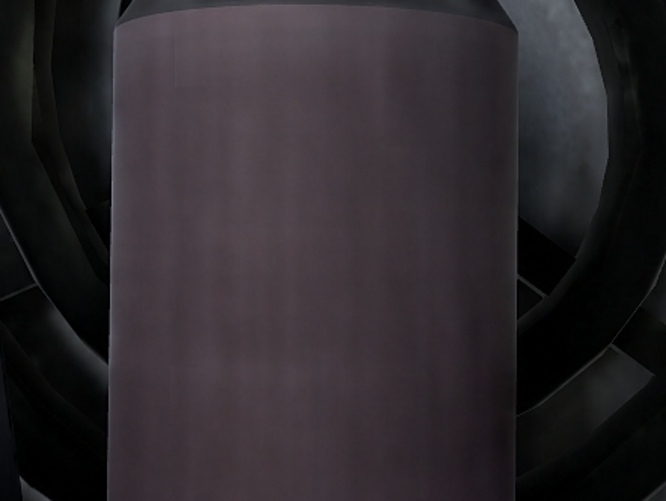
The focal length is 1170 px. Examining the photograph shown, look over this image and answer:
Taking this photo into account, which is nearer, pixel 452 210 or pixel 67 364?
pixel 452 210

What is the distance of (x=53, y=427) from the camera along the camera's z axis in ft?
0.317

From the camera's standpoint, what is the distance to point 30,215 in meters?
0.096

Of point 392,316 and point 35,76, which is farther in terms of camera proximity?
point 35,76

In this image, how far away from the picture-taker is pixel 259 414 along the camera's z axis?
0.068 metres

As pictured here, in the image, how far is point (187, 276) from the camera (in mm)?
70

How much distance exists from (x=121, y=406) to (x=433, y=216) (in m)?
0.023

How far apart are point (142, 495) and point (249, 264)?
1.6 centimetres

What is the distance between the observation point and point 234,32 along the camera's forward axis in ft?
0.223

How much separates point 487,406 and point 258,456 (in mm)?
15

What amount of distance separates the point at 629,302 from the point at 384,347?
0.035 meters

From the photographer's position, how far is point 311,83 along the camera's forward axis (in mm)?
67

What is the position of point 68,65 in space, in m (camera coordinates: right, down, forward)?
(-0.024, -0.017, 0.107)

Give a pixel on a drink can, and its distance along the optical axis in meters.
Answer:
[240, 103], 0.068 meters

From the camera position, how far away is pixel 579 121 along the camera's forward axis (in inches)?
4.24

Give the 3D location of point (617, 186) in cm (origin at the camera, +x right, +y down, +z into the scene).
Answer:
(2.4, -0.5, 9.8)

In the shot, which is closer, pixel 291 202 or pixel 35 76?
pixel 291 202

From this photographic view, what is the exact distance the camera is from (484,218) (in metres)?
0.072
